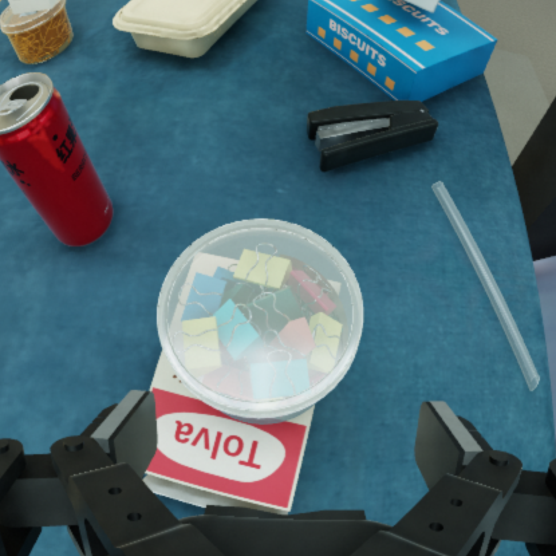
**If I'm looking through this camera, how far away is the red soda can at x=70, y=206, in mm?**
~318 millimeters

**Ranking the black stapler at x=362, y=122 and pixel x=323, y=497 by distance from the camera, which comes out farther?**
The black stapler at x=362, y=122

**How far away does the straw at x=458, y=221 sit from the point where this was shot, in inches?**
~14.6 inches

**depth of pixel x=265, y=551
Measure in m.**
~0.068 meters

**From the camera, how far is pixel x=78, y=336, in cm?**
~33.7 centimeters

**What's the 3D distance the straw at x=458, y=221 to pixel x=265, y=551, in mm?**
~353 millimeters

